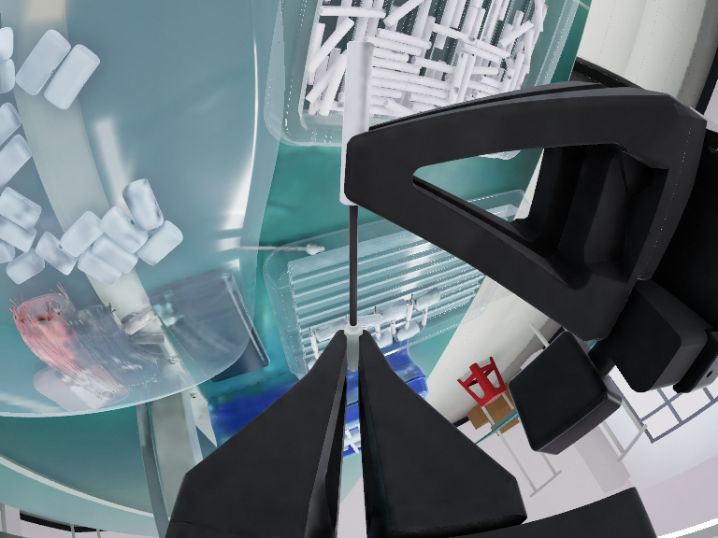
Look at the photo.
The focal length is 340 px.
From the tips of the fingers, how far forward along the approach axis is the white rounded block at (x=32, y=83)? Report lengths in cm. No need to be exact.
4 cm

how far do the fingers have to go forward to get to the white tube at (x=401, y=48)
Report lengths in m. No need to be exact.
0.13 m

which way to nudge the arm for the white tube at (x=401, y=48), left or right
right

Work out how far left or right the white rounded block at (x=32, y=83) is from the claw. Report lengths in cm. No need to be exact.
16 cm left

